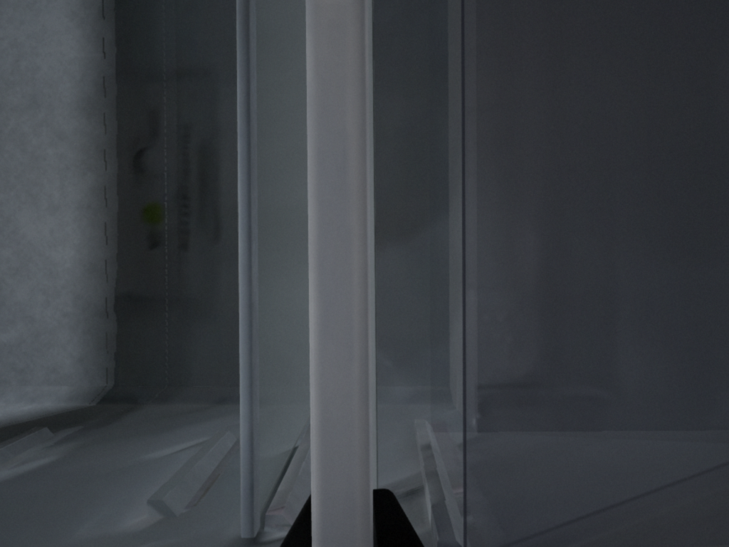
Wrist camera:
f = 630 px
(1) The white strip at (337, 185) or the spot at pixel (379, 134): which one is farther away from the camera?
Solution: spot at pixel (379, 134)
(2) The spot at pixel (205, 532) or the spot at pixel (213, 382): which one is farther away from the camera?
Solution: spot at pixel (213, 382)
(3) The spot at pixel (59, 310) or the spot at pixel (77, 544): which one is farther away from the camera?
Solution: spot at pixel (59, 310)
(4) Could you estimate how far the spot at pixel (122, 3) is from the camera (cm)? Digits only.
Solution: 66.0
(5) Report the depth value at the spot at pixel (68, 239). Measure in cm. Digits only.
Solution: 66.5
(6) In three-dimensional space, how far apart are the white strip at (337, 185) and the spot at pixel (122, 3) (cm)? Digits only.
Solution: 69.1
